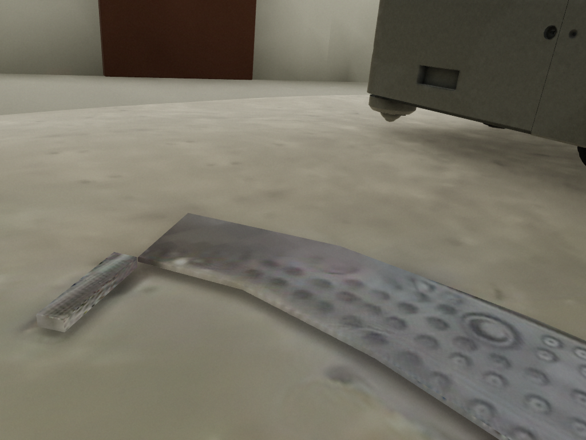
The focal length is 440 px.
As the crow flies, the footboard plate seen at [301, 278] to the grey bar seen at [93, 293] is 12.2 cm.
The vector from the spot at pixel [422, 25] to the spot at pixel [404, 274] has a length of 49.4 cm.
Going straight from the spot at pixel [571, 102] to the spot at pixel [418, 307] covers 37.2 cm.
